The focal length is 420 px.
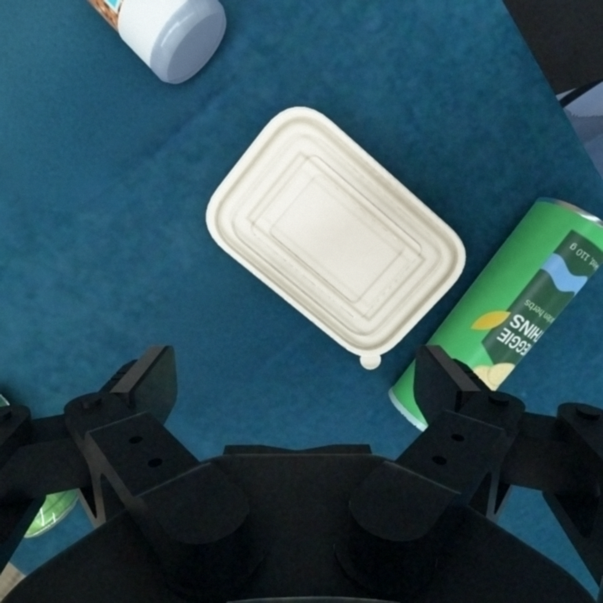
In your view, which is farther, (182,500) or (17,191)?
(17,191)

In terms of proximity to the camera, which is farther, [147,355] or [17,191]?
[17,191]

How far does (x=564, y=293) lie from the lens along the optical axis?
31.1cm

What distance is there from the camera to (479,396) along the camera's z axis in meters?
0.107

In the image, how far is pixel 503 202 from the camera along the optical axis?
358 millimetres

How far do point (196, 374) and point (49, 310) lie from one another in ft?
0.474

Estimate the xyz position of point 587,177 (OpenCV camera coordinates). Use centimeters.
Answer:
(24.1, -10.4, 35.2)

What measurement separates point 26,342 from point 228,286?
7.83 inches

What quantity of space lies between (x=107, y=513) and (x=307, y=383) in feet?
1.059

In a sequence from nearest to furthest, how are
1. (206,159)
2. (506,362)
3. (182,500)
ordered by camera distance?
(182,500), (506,362), (206,159)

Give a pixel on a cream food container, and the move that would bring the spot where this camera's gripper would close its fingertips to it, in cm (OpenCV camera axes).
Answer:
(351,233), offset (4.0, -7.5, 16.7)

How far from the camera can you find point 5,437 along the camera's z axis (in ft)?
0.291

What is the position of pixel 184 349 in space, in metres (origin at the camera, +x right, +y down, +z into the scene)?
(-0.110, 0.044, 0.393)

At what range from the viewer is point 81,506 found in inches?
17.27

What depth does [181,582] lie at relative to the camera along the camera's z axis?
0.056 meters

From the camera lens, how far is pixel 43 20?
0.323 m

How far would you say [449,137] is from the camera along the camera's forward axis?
1.129 feet

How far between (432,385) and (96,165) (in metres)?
0.335
